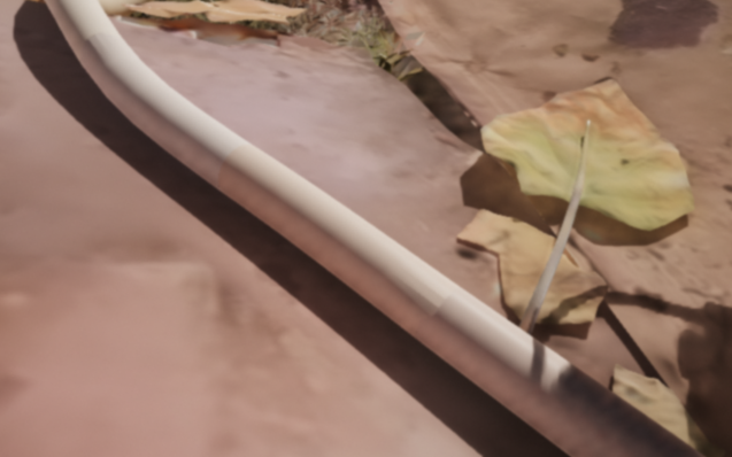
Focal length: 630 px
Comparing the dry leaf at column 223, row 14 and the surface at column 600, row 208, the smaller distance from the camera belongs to the surface at column 600, row 208.
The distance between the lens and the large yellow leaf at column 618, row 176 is 37 cm.
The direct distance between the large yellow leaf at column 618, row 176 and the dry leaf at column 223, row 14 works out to 32 cm.
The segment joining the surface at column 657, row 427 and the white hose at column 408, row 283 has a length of 10 cm.
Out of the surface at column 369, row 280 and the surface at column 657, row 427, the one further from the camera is the surface at column 369, row 280.
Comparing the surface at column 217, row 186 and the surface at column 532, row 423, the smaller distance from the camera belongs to the surface at column 532, row 423.
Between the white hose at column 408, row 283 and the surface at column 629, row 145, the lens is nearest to the white hose at column 408, row 283.
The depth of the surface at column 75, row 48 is 36 cm.
